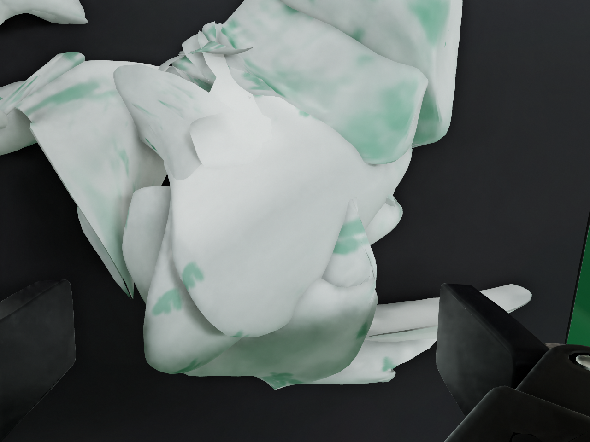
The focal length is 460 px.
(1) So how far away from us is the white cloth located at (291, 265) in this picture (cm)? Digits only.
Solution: 9.6
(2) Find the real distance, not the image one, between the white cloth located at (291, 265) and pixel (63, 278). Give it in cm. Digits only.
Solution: 8.0
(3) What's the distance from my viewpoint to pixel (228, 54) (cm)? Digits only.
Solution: 11.7
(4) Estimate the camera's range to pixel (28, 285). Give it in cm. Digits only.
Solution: 13.5
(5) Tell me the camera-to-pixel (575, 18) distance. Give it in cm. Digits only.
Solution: 13.8
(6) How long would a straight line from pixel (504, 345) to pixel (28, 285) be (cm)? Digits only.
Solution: 12.8
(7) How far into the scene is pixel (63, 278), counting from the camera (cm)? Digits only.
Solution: 13.6
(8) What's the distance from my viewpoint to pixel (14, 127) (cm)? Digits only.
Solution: 11.1
